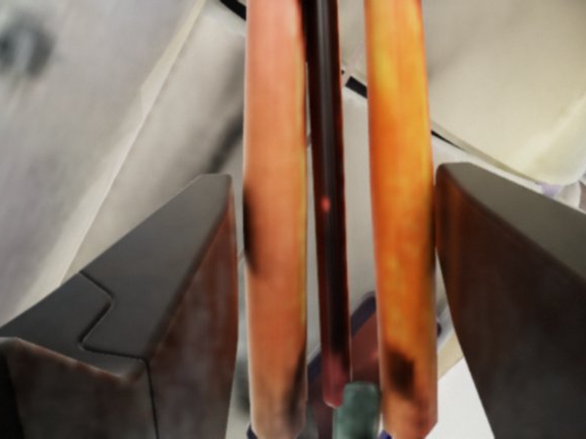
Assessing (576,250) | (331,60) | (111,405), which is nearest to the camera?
(111,405)

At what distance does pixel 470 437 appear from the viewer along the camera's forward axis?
1.268ft

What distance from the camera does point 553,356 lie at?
78 mm

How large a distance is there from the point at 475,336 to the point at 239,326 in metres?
0.070

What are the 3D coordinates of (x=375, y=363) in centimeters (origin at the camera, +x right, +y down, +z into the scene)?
(1.5, 2.5, 15.4)

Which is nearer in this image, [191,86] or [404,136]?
[404,136]

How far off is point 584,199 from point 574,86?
0.216m

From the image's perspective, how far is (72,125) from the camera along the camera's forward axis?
0.418 feet

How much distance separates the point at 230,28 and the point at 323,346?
5.8 cm

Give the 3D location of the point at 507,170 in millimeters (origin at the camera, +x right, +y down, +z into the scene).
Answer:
(38, -9, 156)

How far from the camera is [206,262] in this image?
0.082m

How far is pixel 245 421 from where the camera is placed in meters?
0.166

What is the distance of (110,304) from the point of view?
0.071 m

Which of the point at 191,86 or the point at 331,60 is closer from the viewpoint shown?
the point at 331,60

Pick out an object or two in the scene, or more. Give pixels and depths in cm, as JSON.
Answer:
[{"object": "orange thread snips", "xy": [278, 181], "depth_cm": 10.4}]

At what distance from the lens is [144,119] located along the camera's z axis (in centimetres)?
14.6

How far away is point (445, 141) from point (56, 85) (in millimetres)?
67

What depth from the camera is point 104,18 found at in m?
0.120
